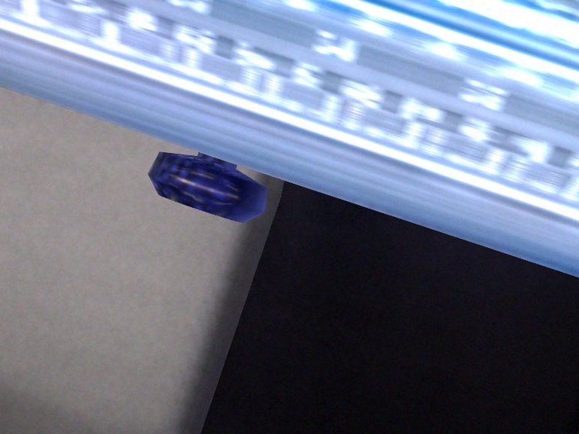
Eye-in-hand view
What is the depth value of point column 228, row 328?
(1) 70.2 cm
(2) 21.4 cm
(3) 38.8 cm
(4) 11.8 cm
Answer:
(1)
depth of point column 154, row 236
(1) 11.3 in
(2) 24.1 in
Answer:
(2)
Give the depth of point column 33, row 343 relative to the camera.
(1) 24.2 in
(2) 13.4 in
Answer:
(1)
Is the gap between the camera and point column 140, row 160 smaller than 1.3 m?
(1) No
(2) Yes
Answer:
(2)
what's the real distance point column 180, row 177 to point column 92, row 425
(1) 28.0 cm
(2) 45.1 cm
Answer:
(2)
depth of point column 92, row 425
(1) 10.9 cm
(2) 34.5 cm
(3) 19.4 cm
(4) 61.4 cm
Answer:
(4)
